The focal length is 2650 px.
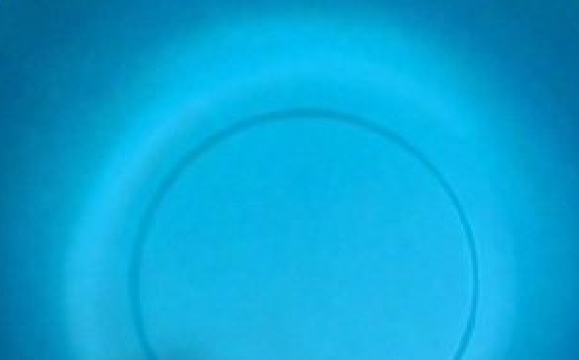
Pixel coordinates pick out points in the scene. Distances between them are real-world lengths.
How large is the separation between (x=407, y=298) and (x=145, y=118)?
7.4cm

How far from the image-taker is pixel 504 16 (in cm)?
59.1

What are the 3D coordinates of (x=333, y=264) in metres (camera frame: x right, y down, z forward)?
(0.010, 0.019, 0.609)

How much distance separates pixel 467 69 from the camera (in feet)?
2.00

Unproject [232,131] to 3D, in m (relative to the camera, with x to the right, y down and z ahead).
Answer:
(-0.013, -0.011, 0.616)

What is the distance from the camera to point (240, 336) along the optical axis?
608mm

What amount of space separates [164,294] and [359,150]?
0.06m

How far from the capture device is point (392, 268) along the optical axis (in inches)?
23.94

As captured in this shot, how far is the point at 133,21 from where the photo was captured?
23.91 inches

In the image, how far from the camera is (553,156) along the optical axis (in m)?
0.60

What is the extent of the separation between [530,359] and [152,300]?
87 mm

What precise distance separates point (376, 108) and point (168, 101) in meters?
0.05

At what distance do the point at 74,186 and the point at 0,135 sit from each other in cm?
2.9

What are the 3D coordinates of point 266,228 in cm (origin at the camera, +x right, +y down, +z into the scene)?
(-0.5, 1.1, 61.2)

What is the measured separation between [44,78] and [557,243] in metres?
0.12

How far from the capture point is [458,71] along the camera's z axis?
24.08 inches

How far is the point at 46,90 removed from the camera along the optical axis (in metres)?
0.60

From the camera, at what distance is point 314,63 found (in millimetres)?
617
